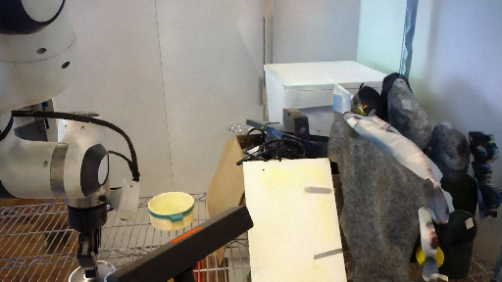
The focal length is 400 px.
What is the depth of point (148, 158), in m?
1.877
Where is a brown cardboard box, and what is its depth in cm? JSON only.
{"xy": [220, 196], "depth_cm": 111.3}
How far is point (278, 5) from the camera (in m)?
1.684
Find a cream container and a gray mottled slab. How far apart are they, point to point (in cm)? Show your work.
Cream container: pixel (175, 217), depth ≈ 103.9 cm
Gray mottled slab: pixel (394, 227), depth ≈ 82.7 cm
Difference in the image plane ≈ 49.6 cm
Depth difference = 103.9 - 82.7 = 21.2 cm
Straight-line distance = √(difference in the image plane² + depth difference²) = √(49.6² + 21.2²) = 53.9 cm
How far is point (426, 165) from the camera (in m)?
0.828
